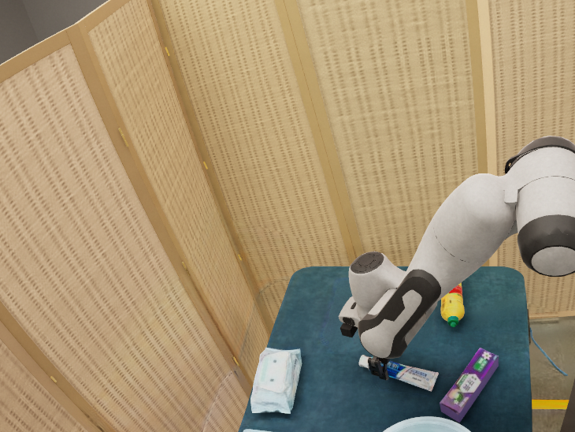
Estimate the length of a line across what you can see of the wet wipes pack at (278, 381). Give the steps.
True size ≈ 10.7 cm
Opposite edges: (255, 376), (297, 385)
Size in the image = sqrt((297 - 255)^2 + (385 - 376)^2) = 43 px
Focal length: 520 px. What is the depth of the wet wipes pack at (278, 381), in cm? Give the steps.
Distance = focal length * true size / size in the image = 520 * 10.7 / 43 = 129.4 cm
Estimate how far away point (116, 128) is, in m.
1.149
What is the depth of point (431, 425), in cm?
103.3
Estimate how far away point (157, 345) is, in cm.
147.5
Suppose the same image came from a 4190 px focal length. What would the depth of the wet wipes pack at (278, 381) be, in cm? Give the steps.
Distance = focal length * true size / size in the image = 4190 * 10.7 / 43 = 1042.6 cm
